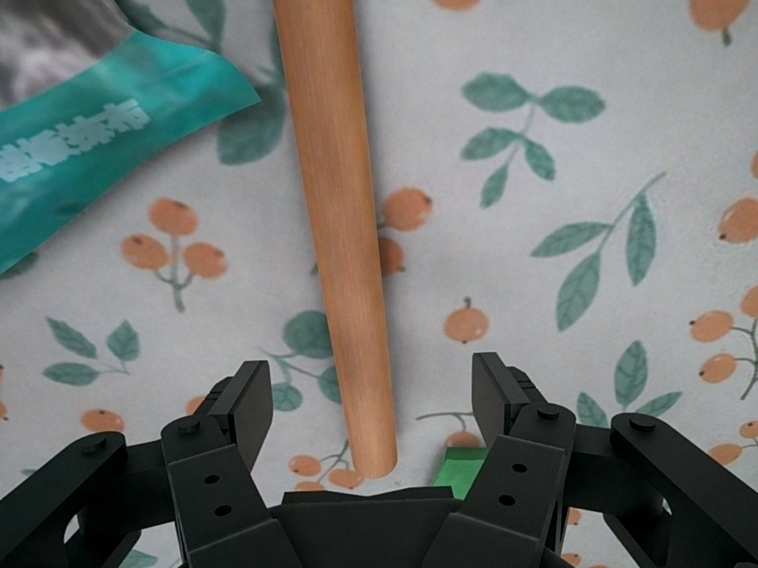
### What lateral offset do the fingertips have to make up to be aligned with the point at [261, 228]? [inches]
2 inches to the left.

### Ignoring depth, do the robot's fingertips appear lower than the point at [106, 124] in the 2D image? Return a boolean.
True.

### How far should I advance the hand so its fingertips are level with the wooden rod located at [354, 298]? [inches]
2 inches.

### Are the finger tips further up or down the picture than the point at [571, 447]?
Up.

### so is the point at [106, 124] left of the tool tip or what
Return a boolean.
True

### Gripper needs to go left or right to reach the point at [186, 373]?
Left.

